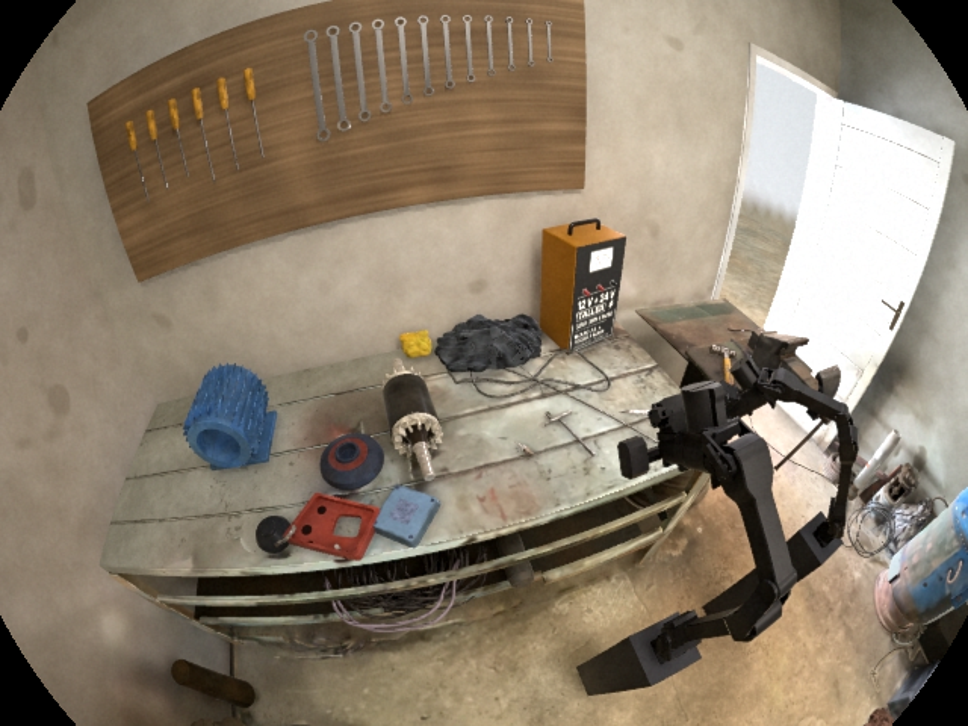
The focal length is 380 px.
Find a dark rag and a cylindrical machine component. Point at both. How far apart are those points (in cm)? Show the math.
Dark rag: at (478, 350), depth ≈ 124.9 cm
Cylindrical machine component: at (401, 409), depth ≈ 93.8 cm
Difference across the image ≈ 25.0 cm
Depth difference = 124.9 − 93.8 = 31.1 cm
Distance = √(difference across the image² + depth difference²) = √(25.0² + 31.1²) = 39.9 cm
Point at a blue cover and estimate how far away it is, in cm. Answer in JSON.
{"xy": [409, 528], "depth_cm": 78.2}
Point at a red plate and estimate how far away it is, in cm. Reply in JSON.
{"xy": [309, 533], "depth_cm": 77.8}
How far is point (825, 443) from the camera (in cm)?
168.4
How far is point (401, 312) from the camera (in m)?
1.297
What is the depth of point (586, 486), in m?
0.877
